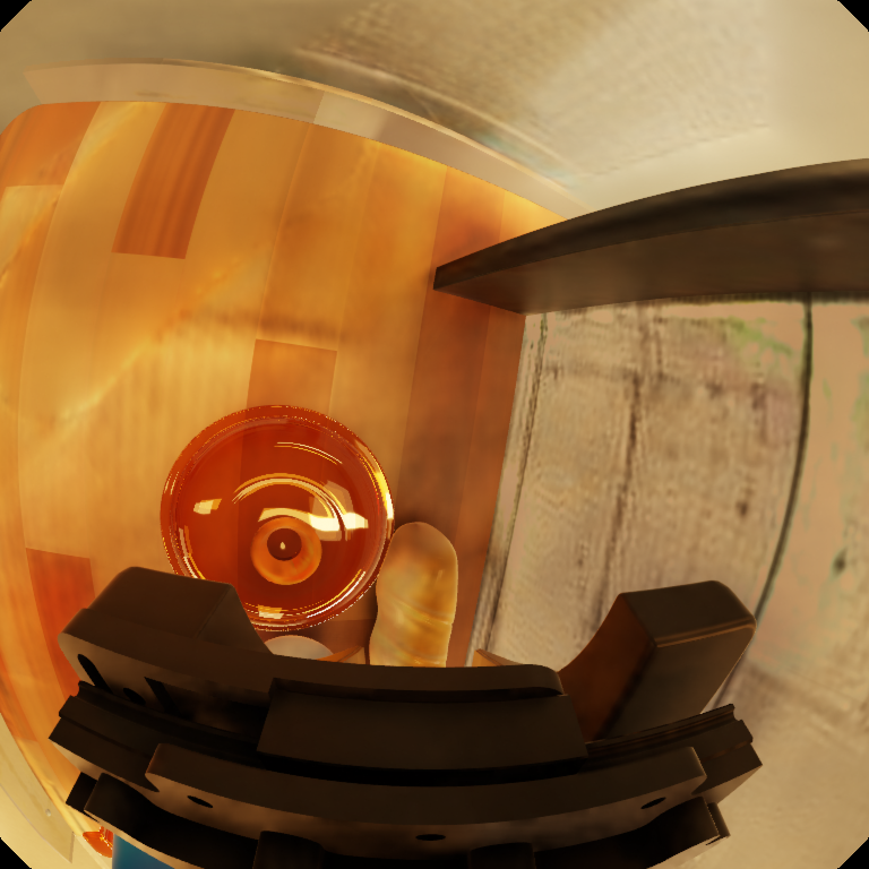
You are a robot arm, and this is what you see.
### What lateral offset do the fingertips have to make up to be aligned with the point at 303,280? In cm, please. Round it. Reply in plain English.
Best guess: 4 cm to the left.

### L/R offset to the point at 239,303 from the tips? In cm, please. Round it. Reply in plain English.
It comes to 6 cm to the left.

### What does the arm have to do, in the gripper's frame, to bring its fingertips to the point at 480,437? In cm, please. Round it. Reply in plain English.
Approximately 3 cm to the right, 7 cm up and 5 cm forward.

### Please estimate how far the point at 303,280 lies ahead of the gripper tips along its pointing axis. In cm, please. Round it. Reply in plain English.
4 cm forward.

